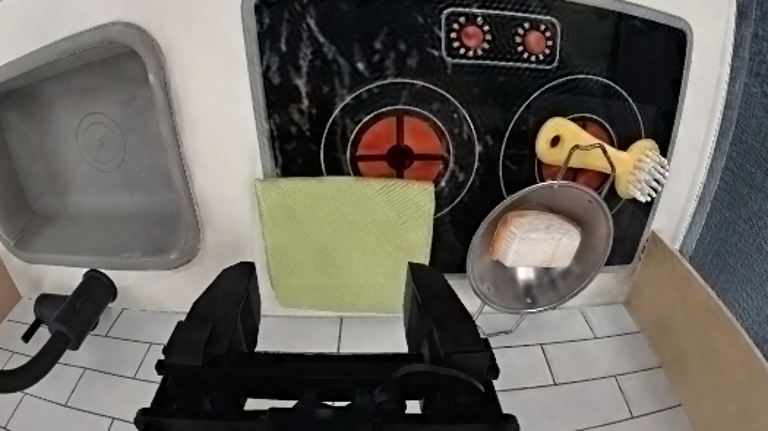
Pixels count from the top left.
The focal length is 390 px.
In the wrist camera view, aligning the jaws with the yellow brush at (635, 177) takes a move of 17.9 cm right and 2.5 cm up.
To grasp the metal container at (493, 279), the jaws have to slide right.
In the left-right direction, the green cloth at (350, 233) is displaced from the claw by 0.8 cm right.
In the photo, point (590, 233) is found to the right of the gripper.
The forward distance from the fingertips along the gripper's axis to point (590, 233) is 7.8 cm.
From the lens, the green cloth is about 24.4 cm away.
The remaining forward travel before the fingers are even with point (345, 222) is 9.8 cm.
